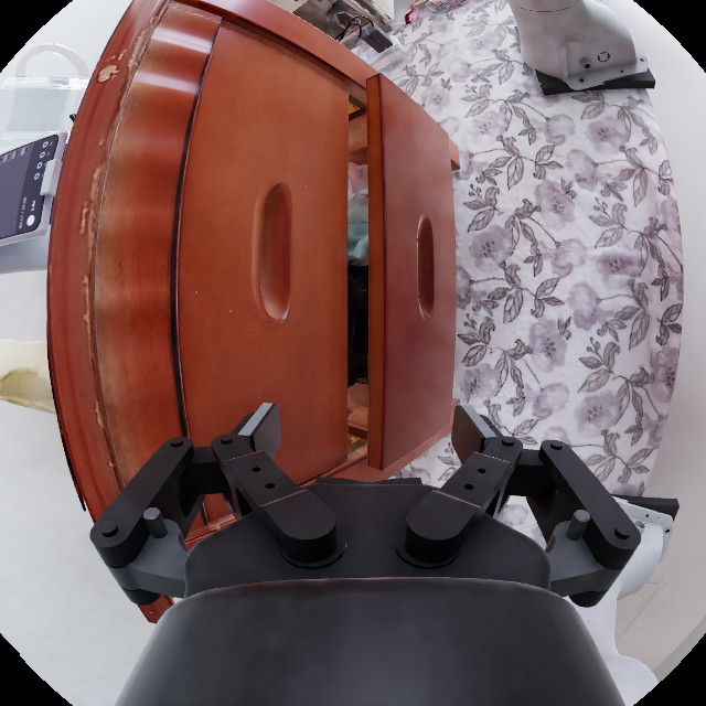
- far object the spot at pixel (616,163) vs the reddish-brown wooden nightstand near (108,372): The spot at pixel (616,163).
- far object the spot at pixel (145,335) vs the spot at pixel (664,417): The spot at pixel (664,417).
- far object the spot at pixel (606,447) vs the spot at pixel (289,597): The spot at pixel (606,447).
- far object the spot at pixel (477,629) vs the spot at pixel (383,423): The spot at pixel (383,423).
